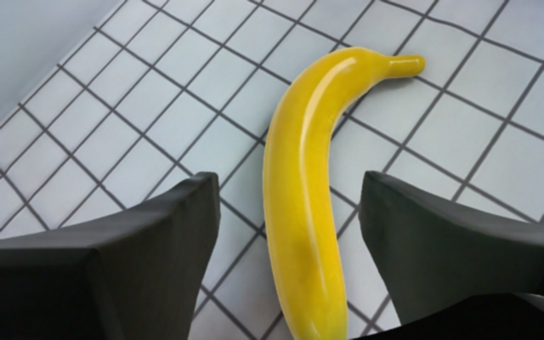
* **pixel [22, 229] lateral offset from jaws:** 0.19m left
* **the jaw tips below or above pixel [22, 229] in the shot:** above
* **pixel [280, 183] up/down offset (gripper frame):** 0.01m down
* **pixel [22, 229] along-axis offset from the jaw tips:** 0.08m
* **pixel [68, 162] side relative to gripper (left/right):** left
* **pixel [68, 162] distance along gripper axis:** 0.11m
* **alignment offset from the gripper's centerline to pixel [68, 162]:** 0.17m left, 0.03m down
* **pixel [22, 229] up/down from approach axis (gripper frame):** 0.07m down
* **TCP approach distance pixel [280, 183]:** 0.03m
